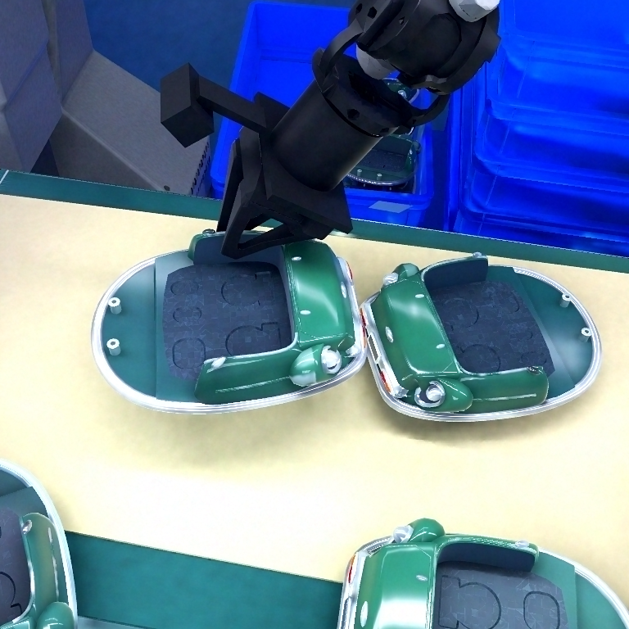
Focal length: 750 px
The green shell @ (270, 323) has a depth from the camera of 542 millimeters.
The spot at (339, 61) sits 471 millimeters from the camera.
The estimated depth of the spot at (227, 80) from the camera is 2034 millimeters.
